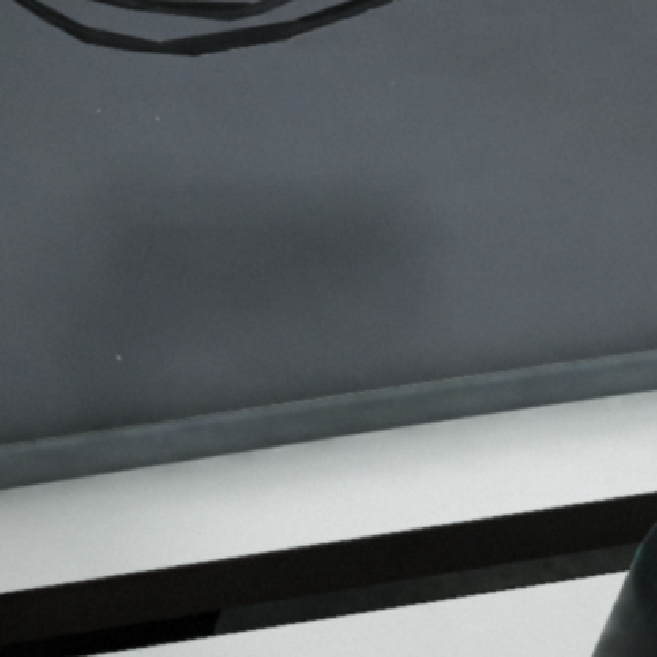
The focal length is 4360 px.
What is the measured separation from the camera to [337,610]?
2346 millimetres

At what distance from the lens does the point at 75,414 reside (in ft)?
4.773

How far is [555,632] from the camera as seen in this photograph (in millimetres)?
1455

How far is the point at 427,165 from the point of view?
1573mm

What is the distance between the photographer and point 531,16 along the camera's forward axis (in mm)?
1640

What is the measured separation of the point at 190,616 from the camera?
1706mm

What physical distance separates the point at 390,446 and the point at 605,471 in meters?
0.076

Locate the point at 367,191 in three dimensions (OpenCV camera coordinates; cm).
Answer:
(1.4, -4.9, 155.7)

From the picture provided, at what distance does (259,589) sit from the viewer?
1.451 m

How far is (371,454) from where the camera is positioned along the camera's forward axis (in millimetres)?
1477

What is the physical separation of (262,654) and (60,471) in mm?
89

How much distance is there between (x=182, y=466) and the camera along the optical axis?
145.4cm

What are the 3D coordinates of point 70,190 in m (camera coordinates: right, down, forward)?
(-0.090, -0.048, 1.524)

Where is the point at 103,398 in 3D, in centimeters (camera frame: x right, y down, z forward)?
(-7.5, 2.3, 146.2)
